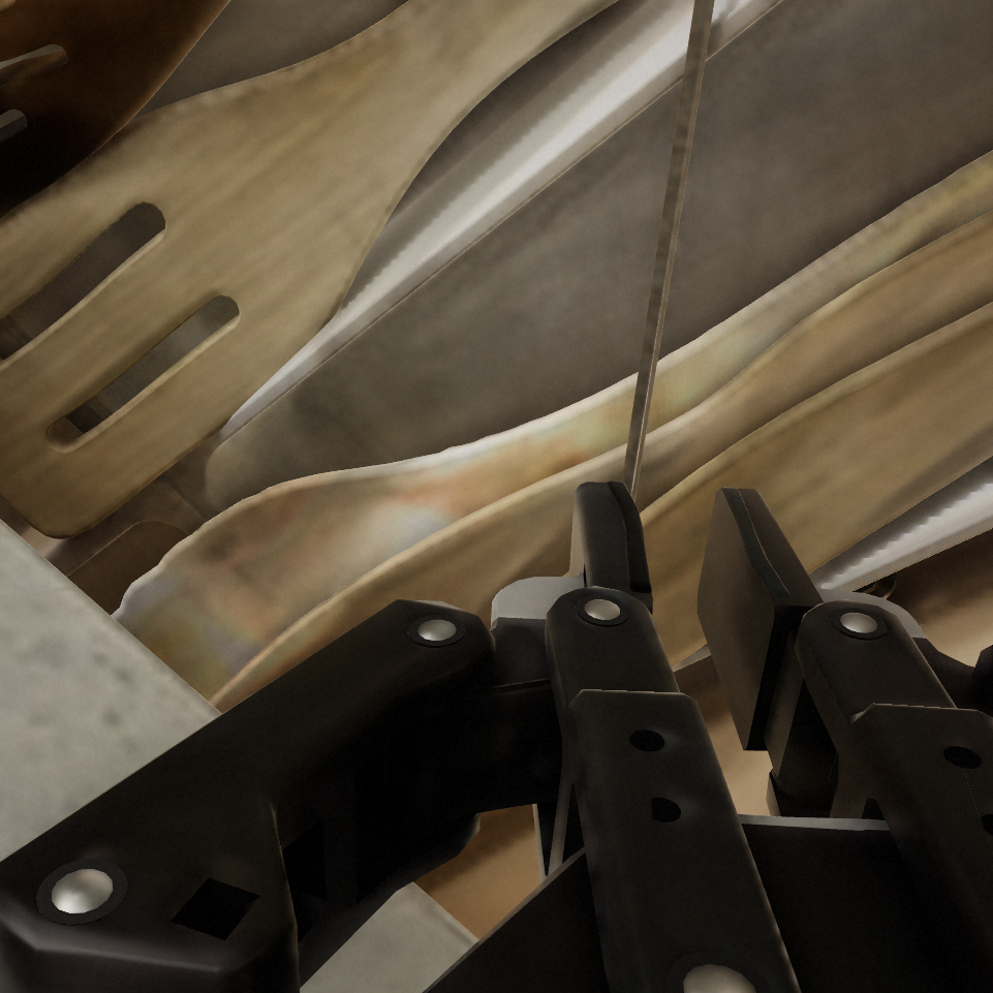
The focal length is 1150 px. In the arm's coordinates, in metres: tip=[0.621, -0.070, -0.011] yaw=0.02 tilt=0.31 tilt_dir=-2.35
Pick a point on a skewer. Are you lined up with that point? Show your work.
Skewer: at (700, 35)
Spot straight below the gripper: (689, 382)
Error right in the image: about -0.008 m
Error up in the image: about 0.062 m
Image right, in the arm's axes = (cos(yaw), sin(yaw)) = (cos(0.02), sin(0.02)) = (1.000, 0.020)
Image up, in the arm's axes = (-sin(yaw), cos(yaw)) = (-0.020, 1.000)
Move = error right * image right + error up * image up = -0.008 * (1.000, 0.020) + 0.062 * (-0.020, 1.000) = (-0.009, 0.062) m
Goal = tip + move = (0.621, -0.070) + (-0.009, 0.062) = (0.612, -0.008) m
Length of the move = sqrt((-0.009)^2 + 0.062^2) = 0.063 m
Lined up (within 0.02 m)? 0.063 >= 0.02, so no
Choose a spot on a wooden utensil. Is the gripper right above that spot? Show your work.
Wooden utensil: at (323, 154)
Spot straight below the gripper: (689, 382)
Error right in the image: about -0.071 m
Error up in the image: about 0.031 m
Image right, in the arm's axes = (cos(yaw), sin(yaw)) = (cos(0.02), sin(0.02)) = (1.000, 0.020)
Image up, in the arm's axes = (-sin(yaw), cos(yaw)) = (-0.020, 1.000)
Move = error right * image right + error up * image up = -0.071 * (1.000, 0.020) + 0.031 * (-0.020, 1.000) = (-0.072, 0.030) m
Goal = tip + move = (0.621, -0.070) + (-0.072, 0.030) = (0.549, -0.040) m
Length of the move = sqrt((-0.072)^2 + 0.030^2) = 0.078 m
Lined up (within 0.02 m)? 0.078 >= 0.02, so no
